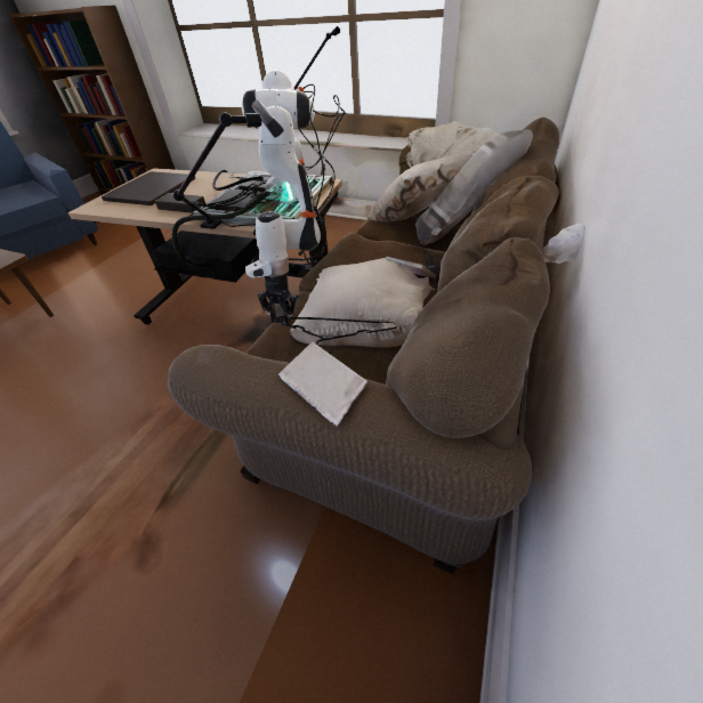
**How far does the cream pillow at x=415, y=199 lie from the point of view of this shot? Reply in plain English.**
The cream pillow at x=415, y=199 sits about 1757 mm away.

**More than 1500 mm between the camera and the white rectangular slab at x=313, y=385?**
No

**How far away from the viewer does the striped pillow at x=430, y=221 sit? Reply in plain English.**
It's about 1741 mm away.

**What's the as-the-crow-flies distance from the cream pillow at x=415, y=199 to point x=191, y=298? Reply in plain English.**
I get 1573 mm.

